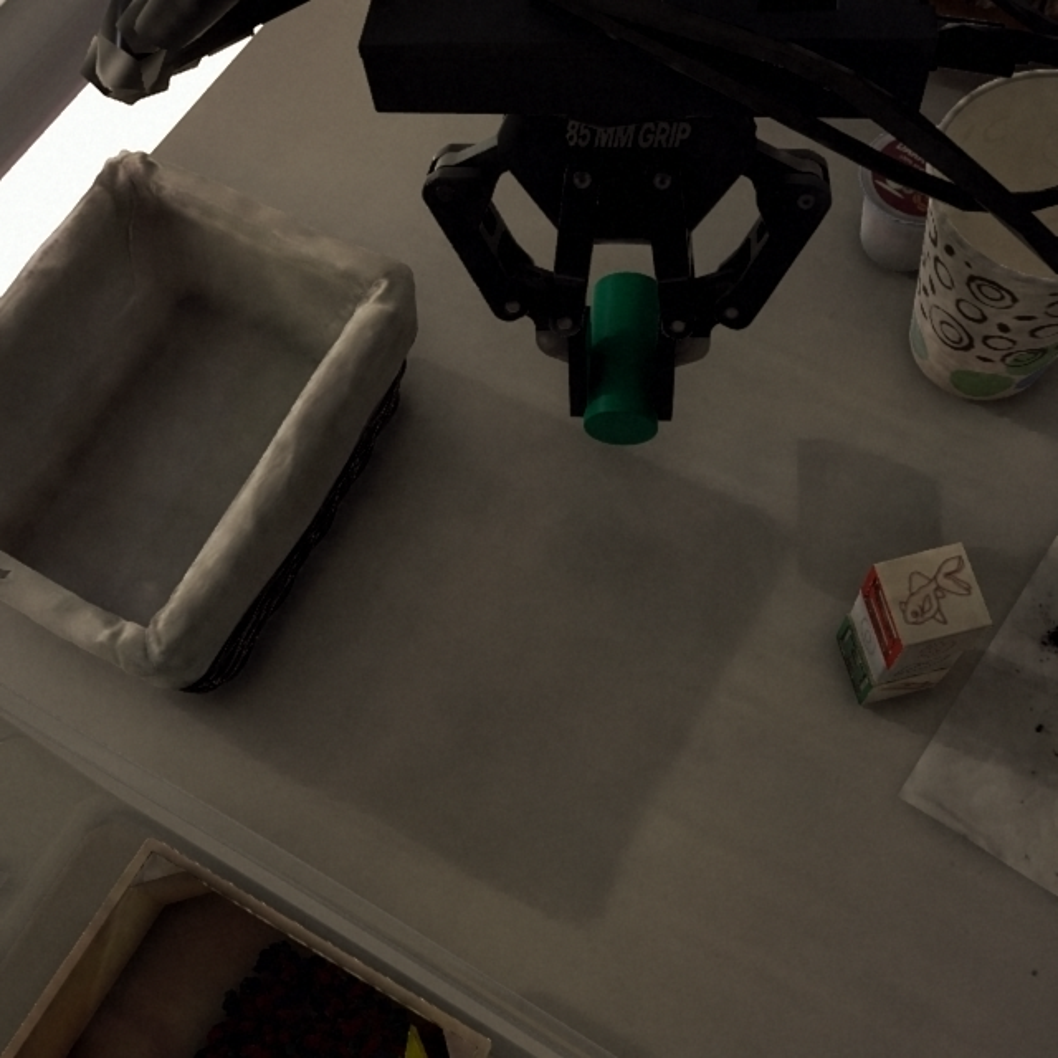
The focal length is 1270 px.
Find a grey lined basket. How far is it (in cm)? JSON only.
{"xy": [151, 405], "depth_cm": 55.9}
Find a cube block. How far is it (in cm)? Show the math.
Location: (921, 614)
Edges: (913, 553), (939, 655)
Apparent size = sqrt((939 - 913)^2 + (655 - 553)^2) = 105 px
Physical size ≈ 3.7 cm
Distance = focal length * physical size / apparent size = 1270 * 3.7 / 105 = 44.8 cm
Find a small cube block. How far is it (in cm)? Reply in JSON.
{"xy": [908, 685], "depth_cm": 47.4}
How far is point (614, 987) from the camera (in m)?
0.463
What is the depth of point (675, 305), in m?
0.438
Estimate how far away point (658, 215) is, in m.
0.412
